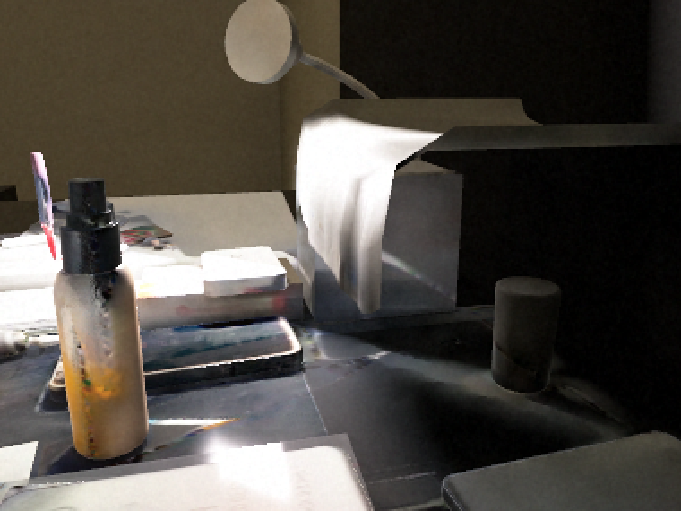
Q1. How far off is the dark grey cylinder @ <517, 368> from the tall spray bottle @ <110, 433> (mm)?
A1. ~247 mm

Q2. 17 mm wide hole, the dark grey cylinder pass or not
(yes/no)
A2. no

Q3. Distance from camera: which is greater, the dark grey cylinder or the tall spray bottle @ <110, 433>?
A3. the dark grey cylinder

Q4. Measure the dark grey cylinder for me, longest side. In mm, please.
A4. ~77 mm

